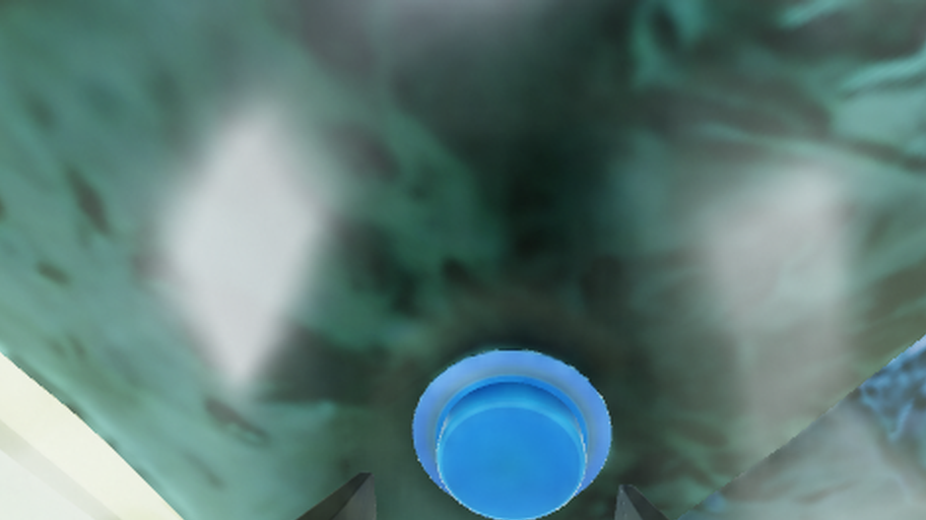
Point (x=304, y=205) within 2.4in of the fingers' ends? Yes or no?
No.

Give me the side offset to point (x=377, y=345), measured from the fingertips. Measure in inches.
Something like 1in left.

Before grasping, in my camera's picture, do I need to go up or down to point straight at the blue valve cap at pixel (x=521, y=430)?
Move up in the image.

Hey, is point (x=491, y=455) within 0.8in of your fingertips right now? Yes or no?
Yes.

